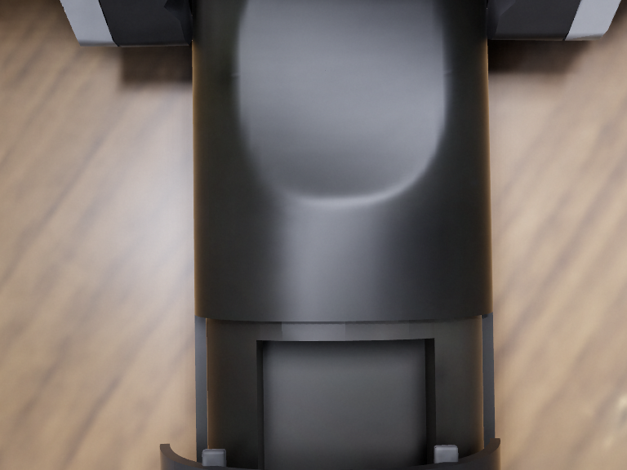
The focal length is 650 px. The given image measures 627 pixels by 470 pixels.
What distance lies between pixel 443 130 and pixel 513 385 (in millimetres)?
43

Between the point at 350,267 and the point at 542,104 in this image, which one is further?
the point at 542,104

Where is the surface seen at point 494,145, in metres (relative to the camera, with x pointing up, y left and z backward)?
(0.014, -0.028, -0.101)

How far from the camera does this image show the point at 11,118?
4.03 inches

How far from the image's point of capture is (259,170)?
0.082m

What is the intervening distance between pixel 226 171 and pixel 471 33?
37 mm

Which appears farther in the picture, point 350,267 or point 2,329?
point 2,329

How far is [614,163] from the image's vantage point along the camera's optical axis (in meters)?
0.101

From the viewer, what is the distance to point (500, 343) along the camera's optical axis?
0.331ft

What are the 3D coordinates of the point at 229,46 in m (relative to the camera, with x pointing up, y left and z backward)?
(0.024, 0.011, -0.084)

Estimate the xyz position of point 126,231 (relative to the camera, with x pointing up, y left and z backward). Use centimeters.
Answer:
(0.1, 2.9, -10.2)

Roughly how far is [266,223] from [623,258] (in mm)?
57

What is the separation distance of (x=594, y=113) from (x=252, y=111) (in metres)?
0.054

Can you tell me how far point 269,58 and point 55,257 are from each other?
4.7 centimetres

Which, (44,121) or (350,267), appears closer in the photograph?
(350,267)

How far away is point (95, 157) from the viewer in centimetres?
10.2

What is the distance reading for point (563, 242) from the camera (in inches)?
3.97

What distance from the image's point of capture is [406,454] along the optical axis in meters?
0.091

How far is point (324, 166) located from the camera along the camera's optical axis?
0.082m

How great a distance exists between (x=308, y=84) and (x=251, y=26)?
0.034 ft

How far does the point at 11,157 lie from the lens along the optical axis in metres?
0.102
